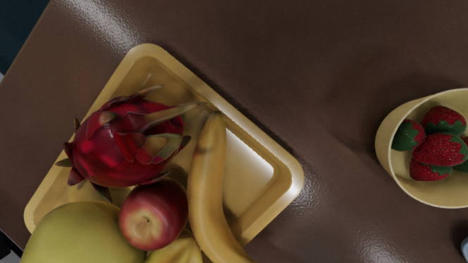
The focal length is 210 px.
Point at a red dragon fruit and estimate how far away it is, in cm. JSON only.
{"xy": [106, 148], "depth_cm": 19.6}
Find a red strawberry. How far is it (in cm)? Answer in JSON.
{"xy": [430, 153], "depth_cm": 21.0}
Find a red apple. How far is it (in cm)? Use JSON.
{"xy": [154, 215], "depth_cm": 22.8}
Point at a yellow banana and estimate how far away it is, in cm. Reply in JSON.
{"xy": [203, 194], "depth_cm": 24.5}
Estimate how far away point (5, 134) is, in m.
0.334
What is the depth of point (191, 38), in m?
0.271
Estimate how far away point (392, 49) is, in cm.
24.1
